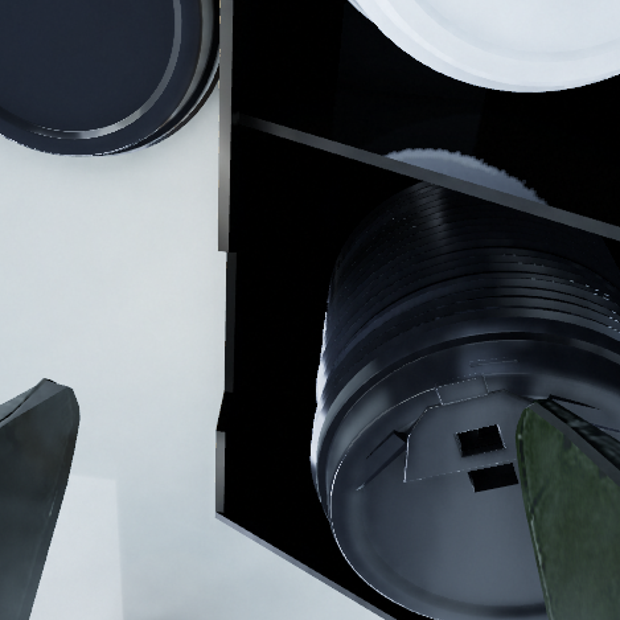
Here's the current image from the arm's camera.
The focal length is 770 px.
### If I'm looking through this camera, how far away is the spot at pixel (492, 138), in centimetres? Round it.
around 19 centimetres

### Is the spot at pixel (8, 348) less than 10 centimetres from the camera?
no

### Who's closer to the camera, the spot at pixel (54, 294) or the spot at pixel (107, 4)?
the spot at pixel (107, 4)

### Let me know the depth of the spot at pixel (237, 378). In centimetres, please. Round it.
around 25 centimetres

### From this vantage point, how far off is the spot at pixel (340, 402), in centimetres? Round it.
around 18 centimetres

